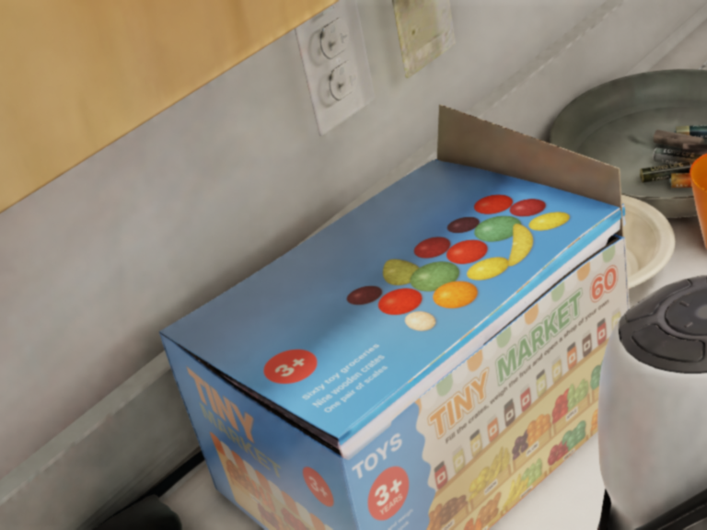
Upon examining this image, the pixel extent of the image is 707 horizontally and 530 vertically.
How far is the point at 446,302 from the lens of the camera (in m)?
0.759

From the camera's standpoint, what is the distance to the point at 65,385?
32.71 inches

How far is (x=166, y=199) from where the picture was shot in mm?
851

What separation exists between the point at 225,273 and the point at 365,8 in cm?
25.2

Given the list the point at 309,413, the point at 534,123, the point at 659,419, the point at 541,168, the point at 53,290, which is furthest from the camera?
the point at 534,123

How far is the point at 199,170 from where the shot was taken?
2.848 feet

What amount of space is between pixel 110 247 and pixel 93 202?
4.0 centimetres

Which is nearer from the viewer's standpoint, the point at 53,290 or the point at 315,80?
the point at 53,290

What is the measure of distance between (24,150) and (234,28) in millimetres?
83

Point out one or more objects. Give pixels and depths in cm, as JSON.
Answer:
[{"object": "battery", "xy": [677, 143], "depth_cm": 116.7}, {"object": "blue toy box", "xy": [350, 373], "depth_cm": 72.2}]

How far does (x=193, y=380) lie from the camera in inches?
31.66

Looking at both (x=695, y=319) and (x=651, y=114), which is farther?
(x=651, y=114)

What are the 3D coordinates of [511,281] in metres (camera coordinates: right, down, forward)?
(0.106, 0.011, 0.762)

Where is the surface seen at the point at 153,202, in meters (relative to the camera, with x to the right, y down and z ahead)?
(-0.148, -0.046, 0.843)

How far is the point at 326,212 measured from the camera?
99.6 centimetres

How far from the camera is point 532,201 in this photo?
83.8 centimetres

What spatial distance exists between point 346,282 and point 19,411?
248mm

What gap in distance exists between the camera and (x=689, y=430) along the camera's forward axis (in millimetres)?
428
